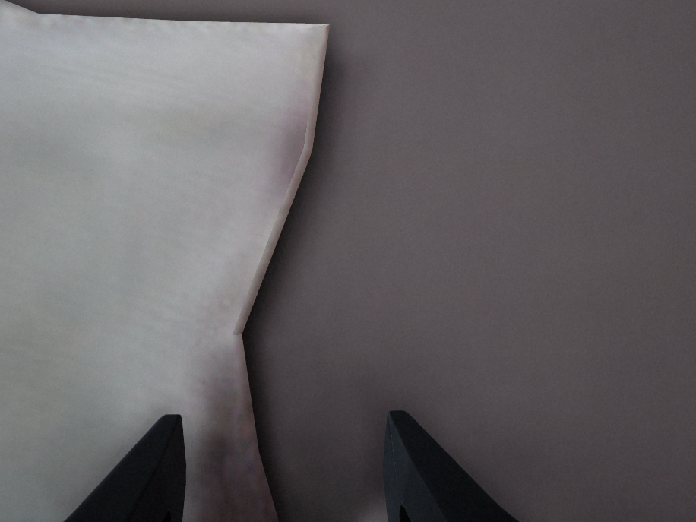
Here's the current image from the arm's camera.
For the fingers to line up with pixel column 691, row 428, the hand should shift four inches to the right.
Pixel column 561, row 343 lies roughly three inches from the fingertips.
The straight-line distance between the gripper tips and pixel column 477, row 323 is two inches.
